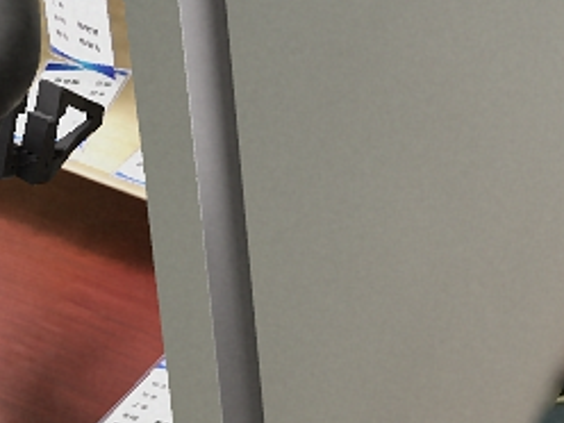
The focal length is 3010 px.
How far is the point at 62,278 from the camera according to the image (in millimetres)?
2237

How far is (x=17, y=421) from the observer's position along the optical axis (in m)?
2.106

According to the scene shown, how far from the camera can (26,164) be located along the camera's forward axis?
1.967 metres

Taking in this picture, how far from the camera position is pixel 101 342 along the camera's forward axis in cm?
217.2

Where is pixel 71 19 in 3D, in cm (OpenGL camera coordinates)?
(-14.5, 13.3, -207.9)

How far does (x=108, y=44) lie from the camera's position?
2.063 meters

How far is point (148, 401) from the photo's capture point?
2112mm

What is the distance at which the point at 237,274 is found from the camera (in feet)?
4.415

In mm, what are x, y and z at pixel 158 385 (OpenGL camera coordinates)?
(-88, -123, -2125)

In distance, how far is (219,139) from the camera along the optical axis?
1302 mm

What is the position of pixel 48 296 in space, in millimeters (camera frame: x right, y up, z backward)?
(-172, -63, -2220)

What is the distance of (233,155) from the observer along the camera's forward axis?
1.310 metres
